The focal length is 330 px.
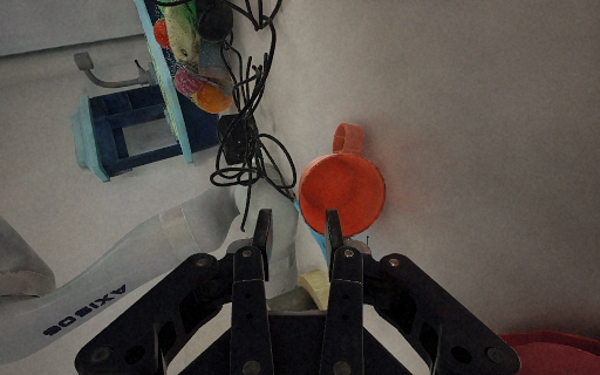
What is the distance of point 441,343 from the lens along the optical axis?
10.4cm

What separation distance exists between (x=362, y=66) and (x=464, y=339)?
15.9cm

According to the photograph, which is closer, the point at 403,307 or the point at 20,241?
the point at 403,307

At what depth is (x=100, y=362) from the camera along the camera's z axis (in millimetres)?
98

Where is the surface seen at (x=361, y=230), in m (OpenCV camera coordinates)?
(0.042, 0.029, 0.225)

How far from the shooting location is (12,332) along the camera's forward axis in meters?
0.334

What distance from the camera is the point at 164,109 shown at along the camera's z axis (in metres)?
0.861

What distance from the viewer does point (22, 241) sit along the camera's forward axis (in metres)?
0.368

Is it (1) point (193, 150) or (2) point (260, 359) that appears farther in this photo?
(1) point (193, 150)

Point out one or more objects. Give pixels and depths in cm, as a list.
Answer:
- orange red cup (353, 184): 25.7 cm

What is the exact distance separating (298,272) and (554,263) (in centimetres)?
42.0

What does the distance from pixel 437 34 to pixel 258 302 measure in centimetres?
13.5

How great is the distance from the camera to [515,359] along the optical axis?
98 millimetres

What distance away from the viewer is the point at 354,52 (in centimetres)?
20.8

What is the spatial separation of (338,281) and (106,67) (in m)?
1.246

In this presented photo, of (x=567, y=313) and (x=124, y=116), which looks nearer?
(x=567, y=313)

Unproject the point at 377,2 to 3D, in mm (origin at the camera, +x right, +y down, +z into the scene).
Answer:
(41, -98, 175)

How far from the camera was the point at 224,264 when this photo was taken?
0.479 ft
